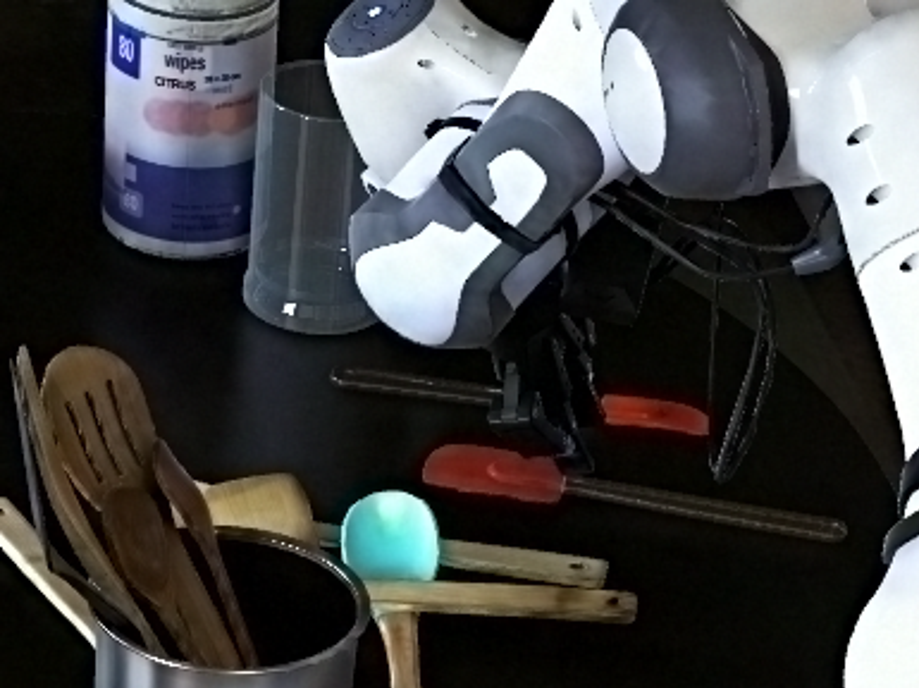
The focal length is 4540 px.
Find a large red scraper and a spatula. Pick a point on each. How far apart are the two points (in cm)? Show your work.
Large red scraper: pixel (459, 467), depth ≈ 276.6 cm
Spatula: pixel (103, 576), depth ≈ 229.7 cm
Gap in the image plane ≈ 17.2 cm
Depth gap = 276.6 - 229.7 = 46.9 cm
Distance = √(gap in the image plane² + depth gap²) = √(17.2² + 46.9²) = 50.0 cm
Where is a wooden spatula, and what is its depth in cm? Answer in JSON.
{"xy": [430, 596], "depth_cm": 260.7}
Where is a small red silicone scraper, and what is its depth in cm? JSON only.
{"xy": [359, 381], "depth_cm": 284.4}
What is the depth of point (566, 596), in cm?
260.8
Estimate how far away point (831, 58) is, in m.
2.039
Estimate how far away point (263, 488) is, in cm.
268.6
